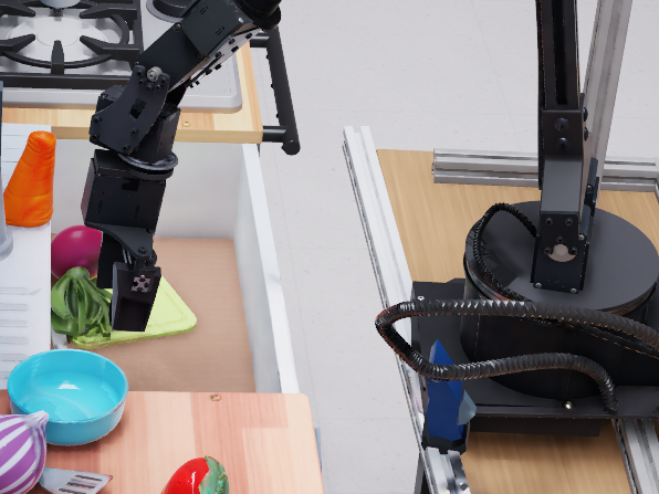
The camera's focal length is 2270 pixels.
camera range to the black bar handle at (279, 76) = 190 cm
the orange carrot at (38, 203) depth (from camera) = 157 cm
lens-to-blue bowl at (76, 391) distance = 143 cm
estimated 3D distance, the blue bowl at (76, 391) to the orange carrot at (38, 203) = 19 cm
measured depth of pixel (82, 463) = 137 cm
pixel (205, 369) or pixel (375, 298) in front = Pixel (205, 369)
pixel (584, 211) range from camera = 140 cm
